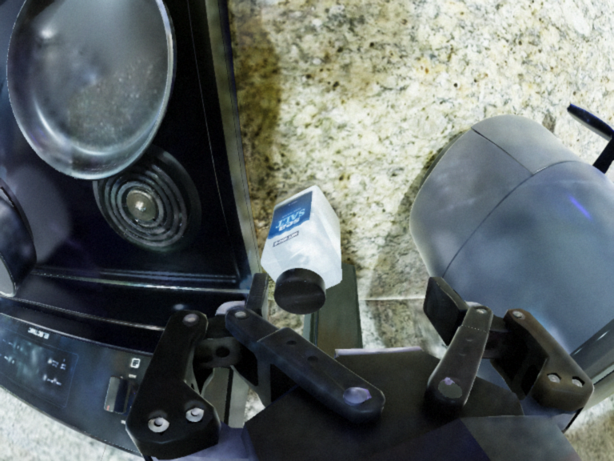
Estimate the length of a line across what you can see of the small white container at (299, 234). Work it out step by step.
Physical size: about 9.9 cm
Edges: (267, 237), (340, 237)
Apparent size = 340 - 267 = 73 px
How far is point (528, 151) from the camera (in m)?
0.23
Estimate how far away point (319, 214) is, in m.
0.36
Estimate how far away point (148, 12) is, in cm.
22.6
